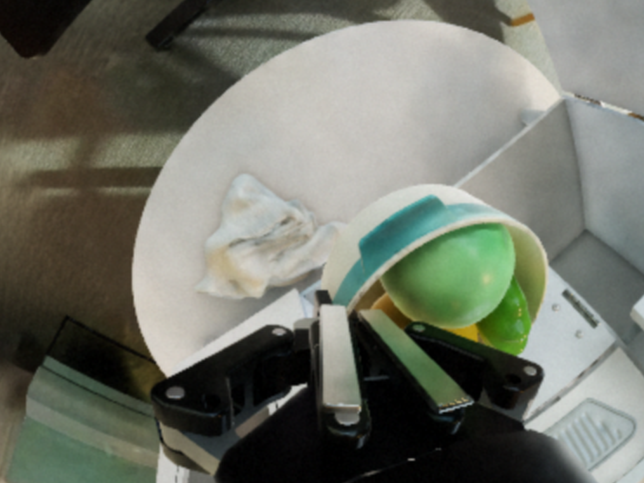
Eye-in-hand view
Input: Checking: how far is the cloth near x=271, y=224 from my camera right now? (Unit: cm)
Output: 39
Input: Is the camera more than 24 cm away from the surface at x=495, y=146? Write 1 for yes and 0 for no.
Output: 1
Input: Work out how far the surface at x=155, y=190 is from the cloth near x=271, y=224. (Unit: cm)
Output: 17
Input: Camera-wise, the surface at x=547, y=350 or the surface at x=155, y=190, which is closer?
Output: surface at x=547, y=350
Input: Find the real distance, not the image one, between the surface at x=453, y=141 and the surface at x=250, y=402. (Unit: cm)
Output: 47
Input: How far is the surface at x=311, y=131 away from the surface at x=495, y=146? (Unit: cm)
Output: 31
Input: What's the distance from my viewpoint to the surface at x=250, y=402? (Unit: cm)
Output: 10
Input: distance the surface at x=257, y=221 and the surface at x=547, y=350
(Unit: cm)
Output: 34
